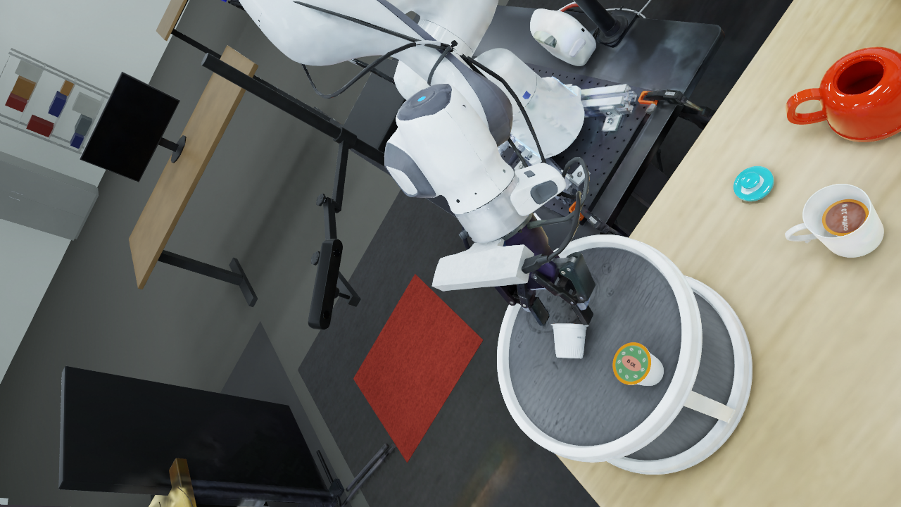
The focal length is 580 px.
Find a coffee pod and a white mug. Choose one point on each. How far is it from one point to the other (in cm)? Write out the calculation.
Coffee pod: at (566, 336), depth ~ 76.2 cm
White mug: at (861, 244), depth ~ 70.8 cm
Gap in the image plane ~ 37.2 cm
Depth gap = 76.2 - 70.8 = 5.4 cm
Distance = sqrt(gap in the image plane**2 + depth gap**2) = sqrt(37.2**2 + 5.4**2) = 37.6 cm
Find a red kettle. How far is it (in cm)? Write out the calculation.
Pixel: (864, 88)
Edges: (843, 56), (843, 138)
Size in the image = 138 - 56 = 82 px
True size ~ 10.8 cm
Distance from the camera = focal length * true size / size in the image = 580 * 10.8 / 82 = 76.4 cm
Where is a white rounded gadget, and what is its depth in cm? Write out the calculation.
Pixel: (564, 33)
Edges: (550, 52), (573, 17)
Size in the image = sqrt((573 - 550)**2 + (52 - 17)**2) = 42 px
True size ~ 10.2 cm
Distance from the camera = focal length * true size / size in the image = 580 * 10.2 / 42 = 140.9 cm
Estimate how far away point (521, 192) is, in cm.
65.7
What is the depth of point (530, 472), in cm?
194.9
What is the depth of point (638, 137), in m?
1.165
